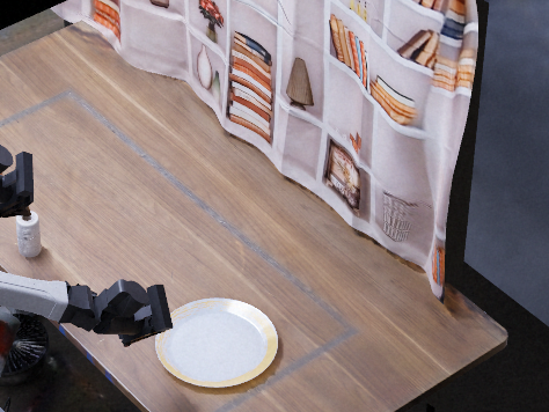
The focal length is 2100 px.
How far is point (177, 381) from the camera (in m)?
4.41
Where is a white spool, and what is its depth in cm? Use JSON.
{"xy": [33, 232], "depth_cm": 460.3}
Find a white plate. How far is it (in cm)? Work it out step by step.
Position in the image: (226, 339)
Edges: (155, 343), (277, 343)
Span in the image = 277 − 155 = 122 px
Actual span ≈ 26.0 cm
Depth = focal length × actual span / span in the image = 2100 × 26.0 / 122 = 447.5 cm
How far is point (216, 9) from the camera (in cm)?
482.6
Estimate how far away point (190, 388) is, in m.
4.39
